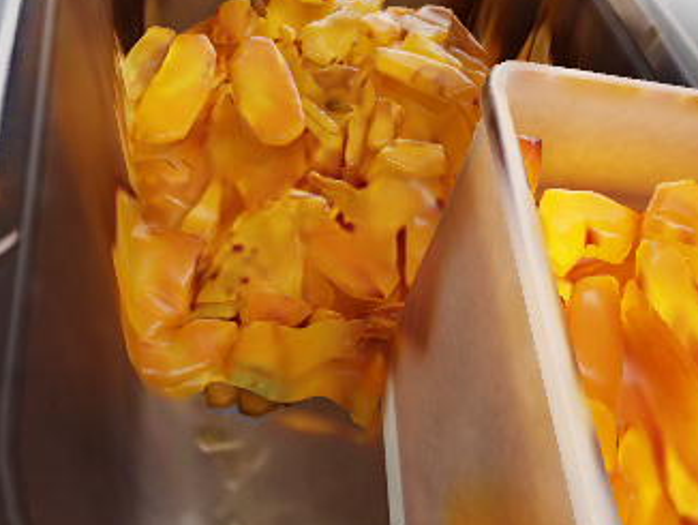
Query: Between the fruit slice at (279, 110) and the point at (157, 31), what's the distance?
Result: about 12.4 cm
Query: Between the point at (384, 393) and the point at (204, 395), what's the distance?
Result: about 10.3 cm
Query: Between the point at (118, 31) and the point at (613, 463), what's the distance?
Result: about 36.8 cm
